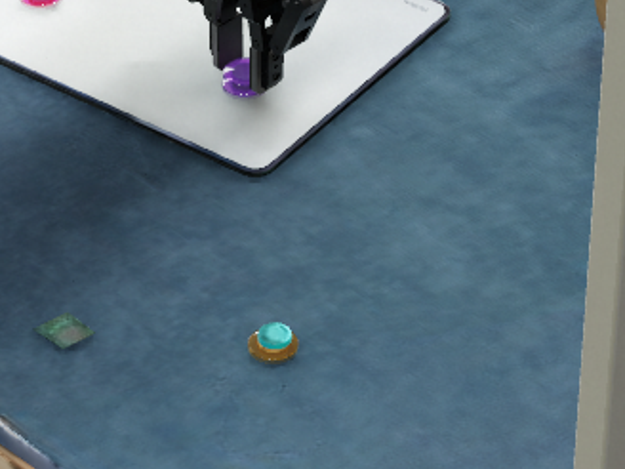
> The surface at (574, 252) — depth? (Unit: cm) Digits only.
195
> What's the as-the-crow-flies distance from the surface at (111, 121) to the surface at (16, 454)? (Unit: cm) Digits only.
30
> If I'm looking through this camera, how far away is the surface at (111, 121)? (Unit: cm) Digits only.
205
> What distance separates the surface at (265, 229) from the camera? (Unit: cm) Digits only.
197
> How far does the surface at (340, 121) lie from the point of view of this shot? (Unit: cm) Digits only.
205
